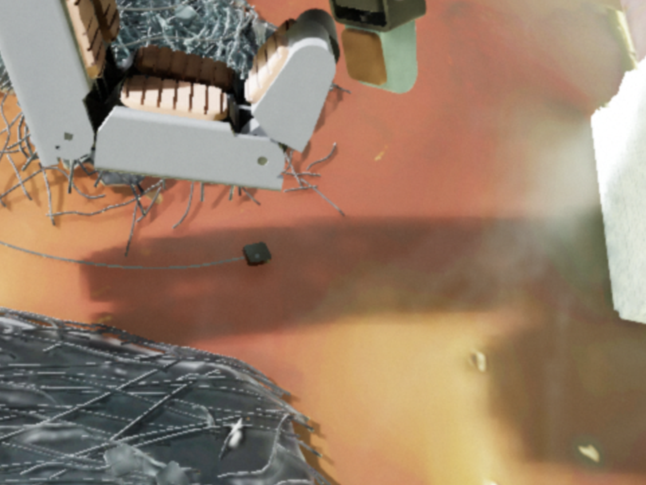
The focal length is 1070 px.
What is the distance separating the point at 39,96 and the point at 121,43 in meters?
0.229

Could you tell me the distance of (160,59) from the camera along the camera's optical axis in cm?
28.1

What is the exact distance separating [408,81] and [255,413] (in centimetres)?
13.5

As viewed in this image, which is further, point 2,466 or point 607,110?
point 607,110

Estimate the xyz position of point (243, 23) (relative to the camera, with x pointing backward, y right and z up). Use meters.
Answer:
(-0.515, -0.038, 0.105)

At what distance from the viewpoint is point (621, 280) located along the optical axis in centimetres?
49.7

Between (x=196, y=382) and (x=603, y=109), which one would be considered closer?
(x=196, y=382)

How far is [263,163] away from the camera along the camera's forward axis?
0.859 feet

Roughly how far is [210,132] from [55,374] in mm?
164

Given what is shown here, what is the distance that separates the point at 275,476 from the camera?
388 mm

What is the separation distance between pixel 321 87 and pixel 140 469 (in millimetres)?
178

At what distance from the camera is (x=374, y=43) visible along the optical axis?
14.11 inches

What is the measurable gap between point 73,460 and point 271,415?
77 millimetres

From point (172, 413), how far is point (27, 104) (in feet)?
0.562

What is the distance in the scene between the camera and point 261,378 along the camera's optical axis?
0.415 metres

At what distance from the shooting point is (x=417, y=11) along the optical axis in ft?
1.171

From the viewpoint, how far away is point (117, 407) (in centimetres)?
38.7

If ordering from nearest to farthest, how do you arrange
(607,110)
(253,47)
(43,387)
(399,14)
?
(399,14) < (43,387) < (253,47) < (607,110)

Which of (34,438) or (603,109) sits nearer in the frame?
(34,438)

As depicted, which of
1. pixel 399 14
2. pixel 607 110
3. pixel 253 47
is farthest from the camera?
pixel 607 110

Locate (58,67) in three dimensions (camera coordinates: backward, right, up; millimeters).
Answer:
(-246, -61, 40)

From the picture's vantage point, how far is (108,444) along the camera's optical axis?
374mm

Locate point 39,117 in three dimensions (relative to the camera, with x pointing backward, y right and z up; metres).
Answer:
(-0.251, -0.066, 0.029)
